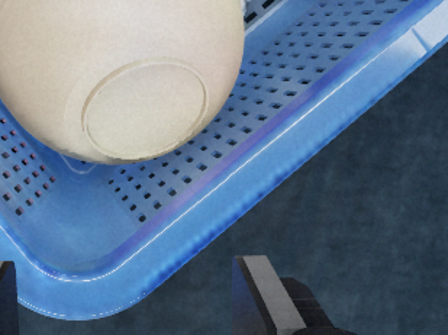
**Question:** does the gripper need to shift left to line up with pixel (70, 73)
(1) No
(2) Yes
**Answer:** 2

**Question:** My hand camera: how far up or down to the beige bowl at pixel (155, 28) from my aim?
(1) up by 5.6 cm
(2) down by 5.6 cm
**Answer:** 1

**Question:** How far laterally do the gripper fingers have to travel to be aligned with the beige bowl at pixel (155, 28)?
**Answer:** Right by 1.0 cm

